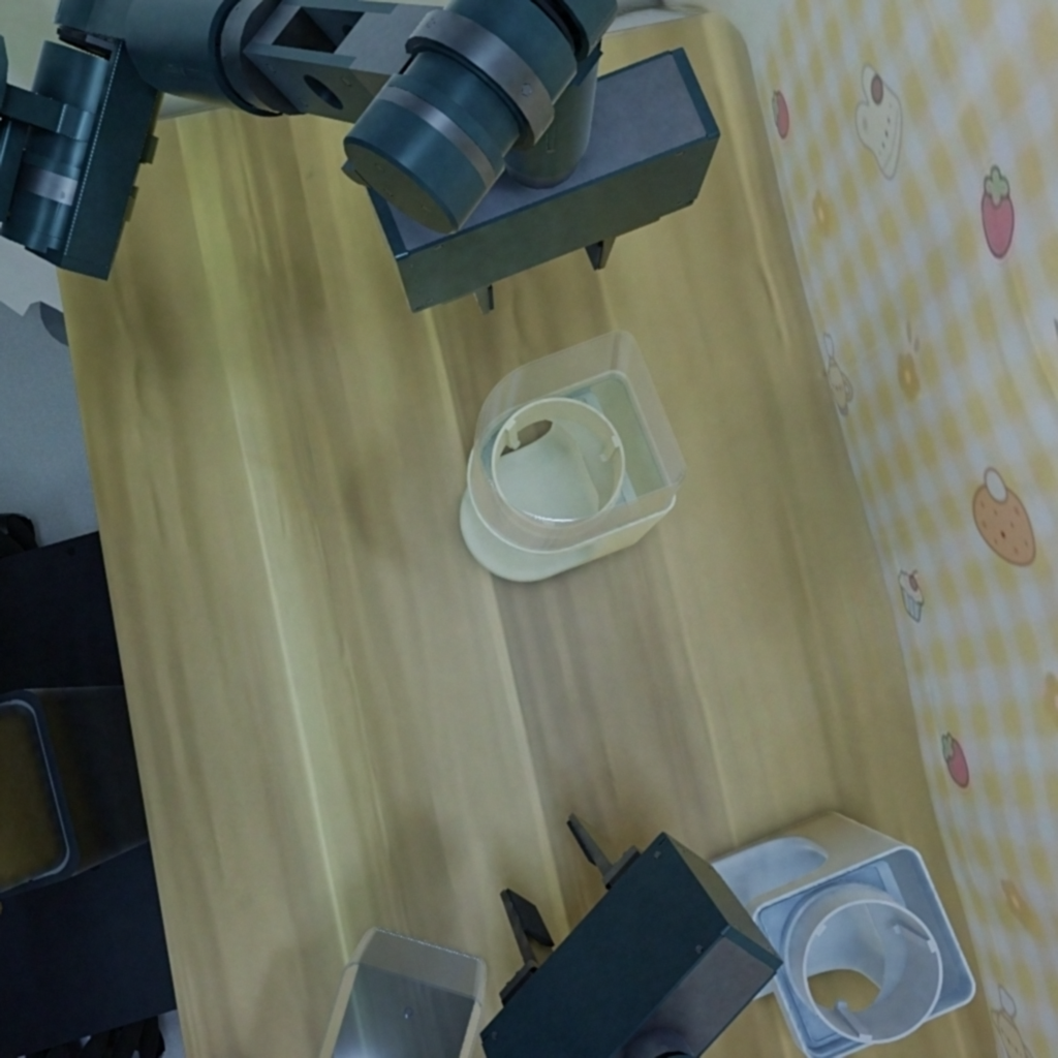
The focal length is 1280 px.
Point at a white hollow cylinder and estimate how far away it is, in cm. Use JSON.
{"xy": [916, 978], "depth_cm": 78.8}
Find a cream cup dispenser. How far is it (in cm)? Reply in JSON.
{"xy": [492, 555], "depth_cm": 99.4}
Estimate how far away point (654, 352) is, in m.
1.026
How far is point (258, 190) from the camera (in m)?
1.038
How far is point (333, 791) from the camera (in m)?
0.985
